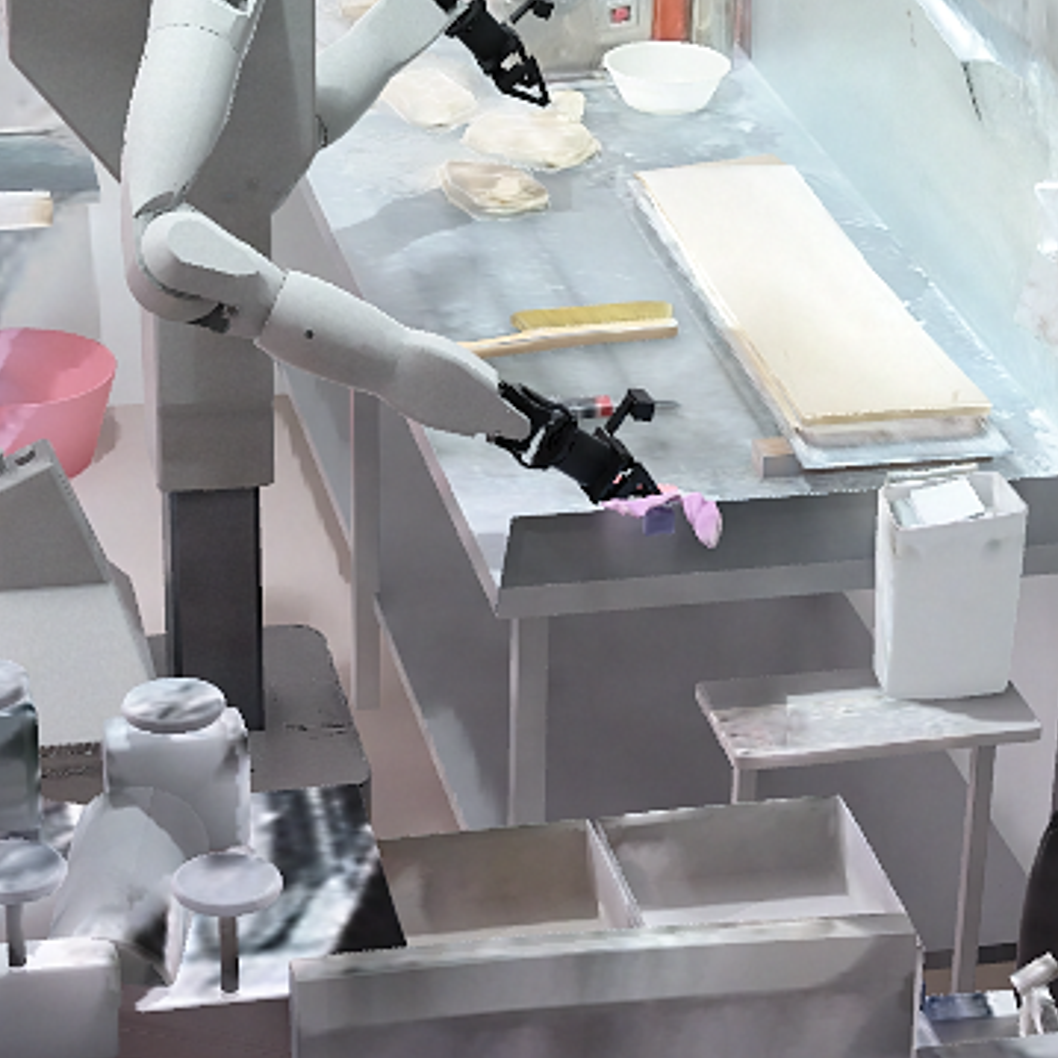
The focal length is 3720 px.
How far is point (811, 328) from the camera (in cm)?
492.3
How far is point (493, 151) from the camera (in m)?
5.611
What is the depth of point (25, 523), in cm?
494.4
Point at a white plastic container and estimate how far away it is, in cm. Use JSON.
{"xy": [923, 570], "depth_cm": 432.7}
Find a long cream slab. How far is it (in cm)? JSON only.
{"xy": [797, 246], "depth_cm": 518.9}
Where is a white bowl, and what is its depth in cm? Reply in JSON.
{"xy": [649, 75], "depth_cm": 591.9}
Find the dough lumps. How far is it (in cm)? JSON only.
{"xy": [428, 163], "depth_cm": 551.5}
